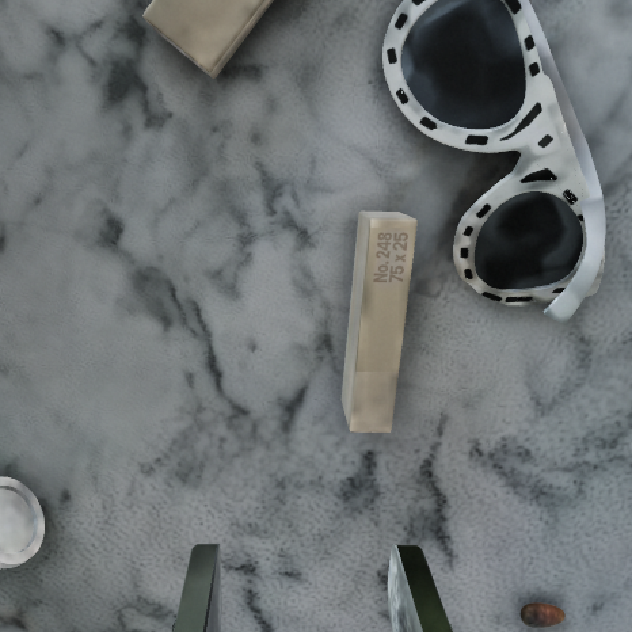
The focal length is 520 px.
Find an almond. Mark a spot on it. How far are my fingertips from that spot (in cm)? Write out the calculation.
Where the fingertips would meet: at (306, 566), depth ≈ 13.1 cm
Almond: at (545, 615), depth ≈ 22.8 cm
Forward = object depth - fingertip depth = 22.8 - 13.1 = 9.7 cm
Right of the fingertips ≈ 11.1 cm
Down from the fingertips ≈ 7.2 cm
Distance = √(forward² + right² + down²) = √(9.7² + 11.1² + 7.2²) = 16.4 cm
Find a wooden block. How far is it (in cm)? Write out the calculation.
Pixel: (366, 398)
Edge pixels: (366, 432), (388, 211)
Span in the image = √((388 - 366)² + (432 - 211)²) = 222 px
Real span ≈ 7.6 cm
Depth = focal length × real span / span in the image = 520 × 7.6 / 222 = 17.8 cm
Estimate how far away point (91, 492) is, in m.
0.215
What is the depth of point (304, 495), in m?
0.217
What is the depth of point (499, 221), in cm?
17.3
